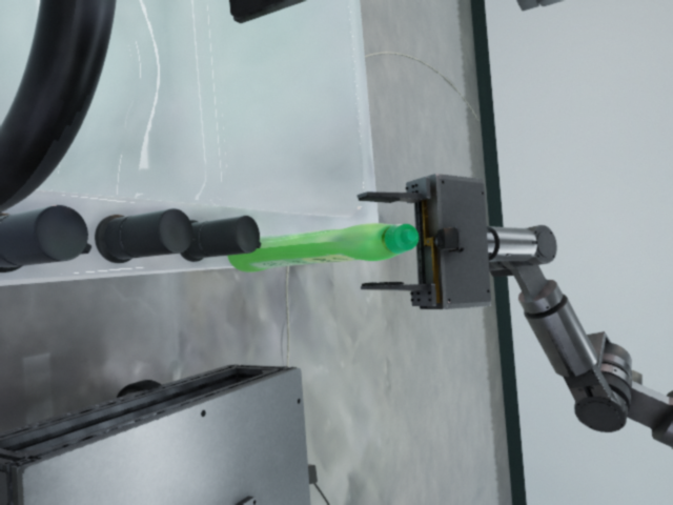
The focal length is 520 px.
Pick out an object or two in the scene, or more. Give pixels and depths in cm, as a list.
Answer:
- green bottle [301,243]: 55.7 cm
- knob [66,238]: 36.2 cm

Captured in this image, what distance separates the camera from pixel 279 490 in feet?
2.919

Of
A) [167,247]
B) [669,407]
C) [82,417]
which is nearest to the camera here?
[167,247]

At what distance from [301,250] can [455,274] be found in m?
0.198

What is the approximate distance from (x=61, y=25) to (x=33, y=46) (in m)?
0.014

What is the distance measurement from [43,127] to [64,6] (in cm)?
4.2

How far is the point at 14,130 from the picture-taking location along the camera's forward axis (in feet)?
0.608

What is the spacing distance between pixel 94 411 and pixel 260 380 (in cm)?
25.9

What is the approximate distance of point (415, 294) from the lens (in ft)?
2.084

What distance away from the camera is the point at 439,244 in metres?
0.598

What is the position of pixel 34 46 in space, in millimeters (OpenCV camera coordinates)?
(-102, -70, 175)

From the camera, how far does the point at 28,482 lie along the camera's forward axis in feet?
1.759

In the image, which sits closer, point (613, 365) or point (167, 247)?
point (167, 247)

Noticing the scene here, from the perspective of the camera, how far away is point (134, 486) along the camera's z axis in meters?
0.644

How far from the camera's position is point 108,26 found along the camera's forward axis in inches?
7.12

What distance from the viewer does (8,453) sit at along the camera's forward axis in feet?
1.915

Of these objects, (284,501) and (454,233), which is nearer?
(454,233)

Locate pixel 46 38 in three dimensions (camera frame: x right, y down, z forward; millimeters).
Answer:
(-96, -71, 172)
